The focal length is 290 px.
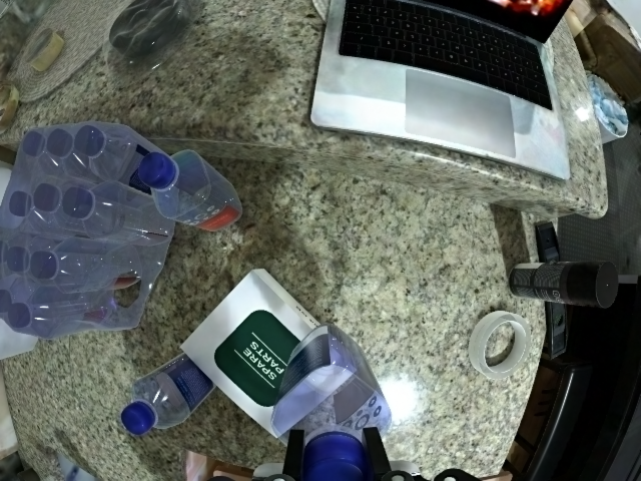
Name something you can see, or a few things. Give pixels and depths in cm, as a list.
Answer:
- dark gray ring (157, 30): 25.5 cm
- glossy black furniture (561, 426): 71.9 cm
- water bottle (201, 201): 26.0 cm

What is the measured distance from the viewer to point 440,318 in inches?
14.63

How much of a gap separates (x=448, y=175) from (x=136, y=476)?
719mm

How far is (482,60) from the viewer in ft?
0.874

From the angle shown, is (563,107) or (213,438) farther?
(213,438)

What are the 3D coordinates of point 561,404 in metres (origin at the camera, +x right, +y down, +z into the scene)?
(0.946, 0.643, 0.737)

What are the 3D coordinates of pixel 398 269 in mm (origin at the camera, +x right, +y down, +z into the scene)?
(103, 38, 378)

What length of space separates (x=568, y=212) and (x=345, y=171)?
1.148ft

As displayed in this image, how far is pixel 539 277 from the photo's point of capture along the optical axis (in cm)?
30.2

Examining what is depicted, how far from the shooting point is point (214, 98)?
0.916ft

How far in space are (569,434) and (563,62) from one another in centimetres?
135.8

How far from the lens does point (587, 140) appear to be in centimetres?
27.3

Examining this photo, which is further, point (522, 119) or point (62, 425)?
point (62, 425)

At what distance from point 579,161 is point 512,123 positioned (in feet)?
0.440

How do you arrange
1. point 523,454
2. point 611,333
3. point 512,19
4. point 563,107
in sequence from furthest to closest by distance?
point 523,454 → point 611,333 → point 563,107 → point 512,19

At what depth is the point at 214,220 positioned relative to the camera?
0.330m

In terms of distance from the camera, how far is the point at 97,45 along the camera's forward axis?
287 mm

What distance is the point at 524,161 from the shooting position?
255 mm
